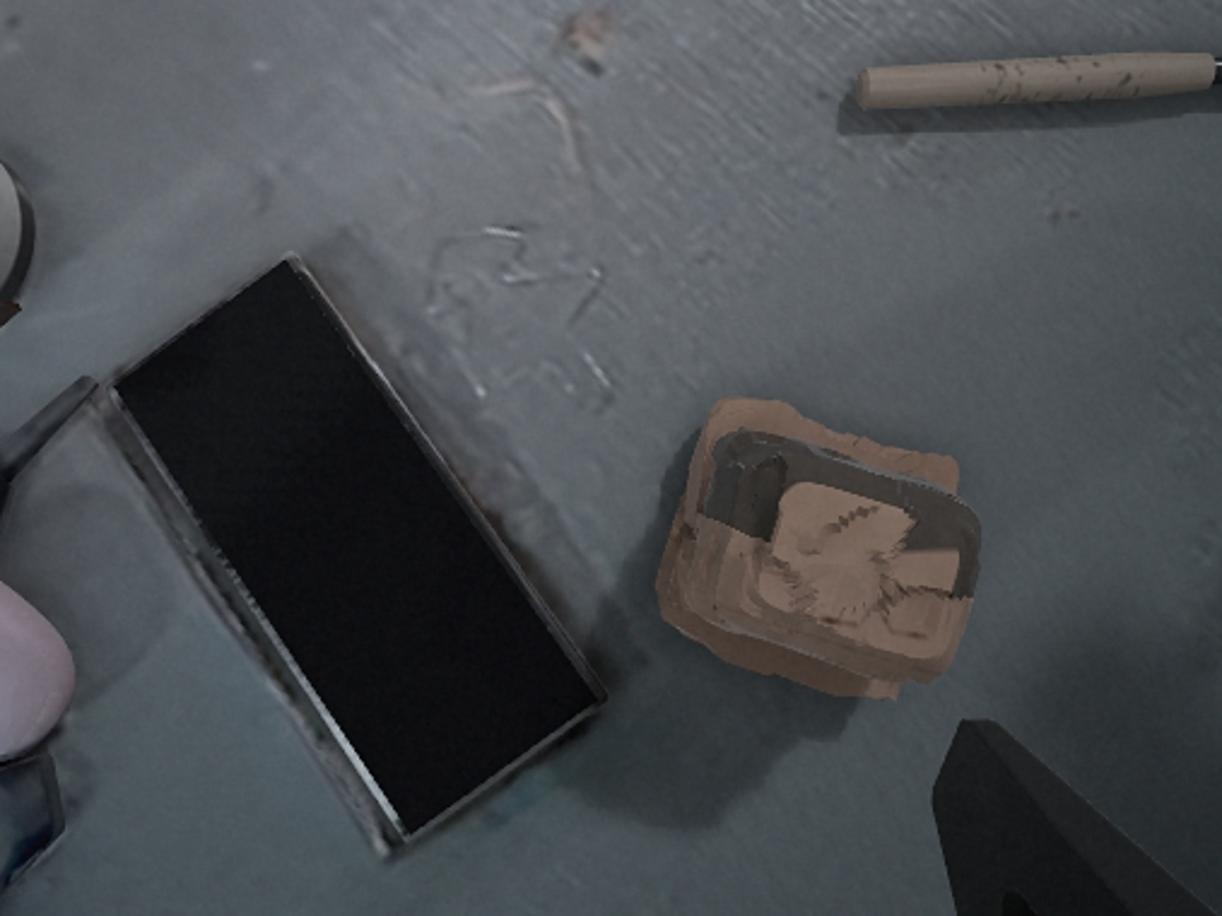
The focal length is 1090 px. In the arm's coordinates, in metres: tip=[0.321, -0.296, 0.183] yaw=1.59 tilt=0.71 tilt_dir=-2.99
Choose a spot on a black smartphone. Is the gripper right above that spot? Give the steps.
Black smartphone: pixel (365, 526)
Spot straight below the gripper: (539, 557)
Gap right in the image ≈ -0.051 m
Gap up in the image ≈ 0.010 m
Image right, in the arm's axes = (cos(yaw), sin(yaw)) = (cos(1.59), sin(1.59)) = (-0.019, 1.000)
Image up, in the arm's axes = (-sin(yaw), cos(yaw)) = (-1.000, -0.019)
Move = gap right · image right + gap up · image up = -0.051 · (-0.019, 1.000) + 0.010 · (-1.000, -0.019) = (-0.009, -0.051) m
Goal = tip + move = (0.321, -0.296) + (-0.009, -0.051) = (0.312, -0.347) m
Length of the move = √((-0.009)² + (-0.051)²) = 0.052 m
Lined up (within 0.02 m)? 0.052 ≥ 0.02, so no
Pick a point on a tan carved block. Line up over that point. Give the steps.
Tan carved block: pixel (760, 517)
Spot straight below the gripper: (539, 557)
Gap right in the image ≈ 0.054 m
Gap up in the image ≈ 0.017 m
Image right, in the arm's axes = (cos(yaw), sin(yaw)) = (cos(1.59), sin(1.59)) = (-0.019, 1.000)
Image up, in the arm's axes = (-sin(yaw), cos(yaw)) = (-1.000, -0.019)
Move = gap right · image right + gap up · image up = 0.054 · (-0.019, 1.000) + 0.017 · (-1.000, -0.019) = (-0.018, 0.054) m
Goal = tip + move = (0.321, -0.296) + (-0.018, 0.054) = (0.303, -0.242) m
Length of the move = √((-0.018)² + 0.054²) = 0.057 m
Lined up to begin with (within 0.02 m)? 0.057 ≥ 0.02, so no
